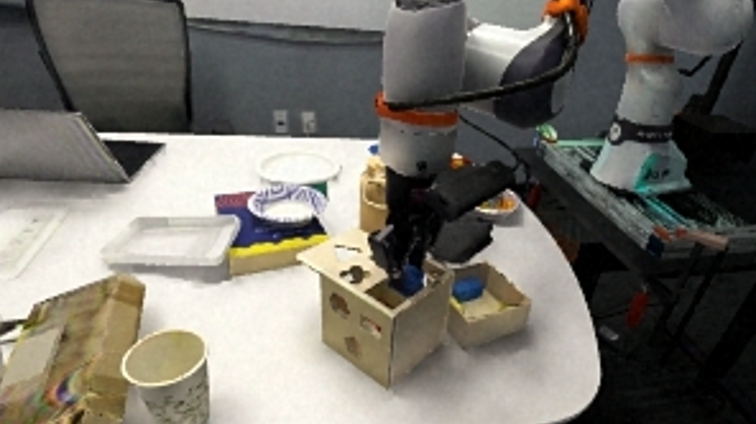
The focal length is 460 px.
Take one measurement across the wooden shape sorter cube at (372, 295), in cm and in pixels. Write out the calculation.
True size ≈ 25.2 cm
Opposite edges: (309, 247), (438, 344)
Size in the image = √((438 − 309)² + (344 − 247)²) = 161 px
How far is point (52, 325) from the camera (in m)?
0.620
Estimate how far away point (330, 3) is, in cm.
213.1
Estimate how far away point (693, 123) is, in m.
1.204
